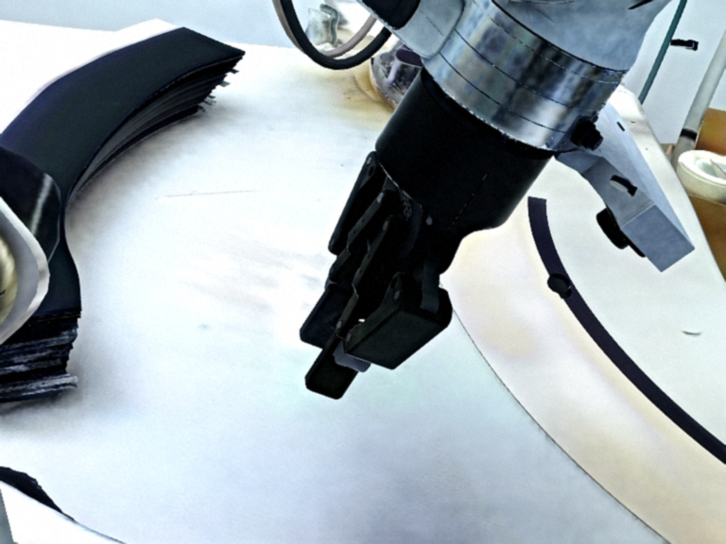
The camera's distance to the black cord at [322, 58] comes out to 1414 mm.
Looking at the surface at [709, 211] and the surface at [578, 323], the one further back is the surface at [709, 211].
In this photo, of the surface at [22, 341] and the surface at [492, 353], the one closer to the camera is the surface at [22, 341].
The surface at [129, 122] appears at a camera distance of 1127 mm.
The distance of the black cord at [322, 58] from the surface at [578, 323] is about 517 mm.
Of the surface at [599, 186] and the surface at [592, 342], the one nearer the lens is the surface at [599, 186].
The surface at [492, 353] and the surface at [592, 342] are 82 mm apart.
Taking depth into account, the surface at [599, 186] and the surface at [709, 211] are 1142 mm apart.
